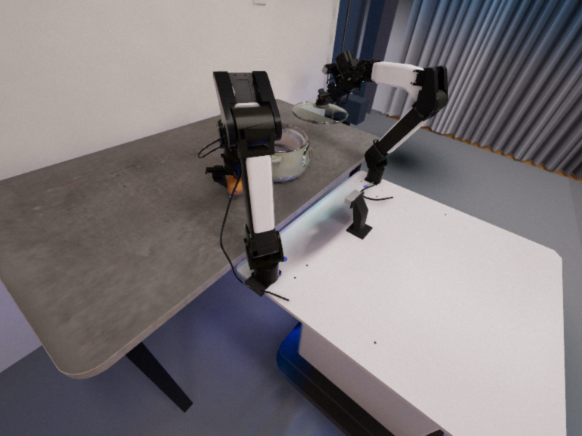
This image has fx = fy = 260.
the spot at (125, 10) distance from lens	919 mm
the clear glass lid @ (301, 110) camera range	1034 mm
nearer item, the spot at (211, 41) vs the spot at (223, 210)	The spot at (223, 210)
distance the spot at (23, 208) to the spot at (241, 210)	595 mm
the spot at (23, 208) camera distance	808 mm
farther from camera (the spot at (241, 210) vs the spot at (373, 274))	The spot at (241, 210)
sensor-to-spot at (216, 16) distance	1146 mm
